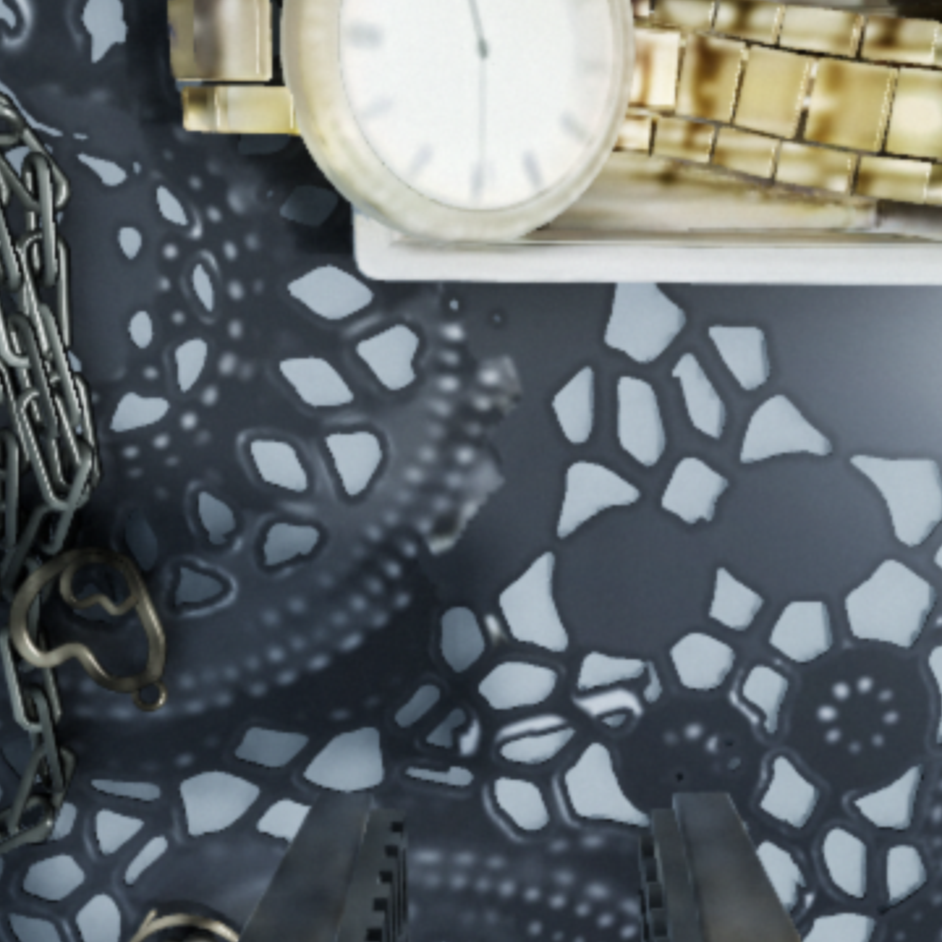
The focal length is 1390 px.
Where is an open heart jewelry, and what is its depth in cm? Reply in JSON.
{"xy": [145, 610], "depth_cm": 18.0}
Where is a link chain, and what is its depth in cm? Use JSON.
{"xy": [64, 388], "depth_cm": 17.0}
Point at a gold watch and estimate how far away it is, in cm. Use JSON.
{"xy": [519, 92], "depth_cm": 13.2}
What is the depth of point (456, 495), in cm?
17.5
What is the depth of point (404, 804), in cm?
18.8
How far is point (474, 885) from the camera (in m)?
0.190
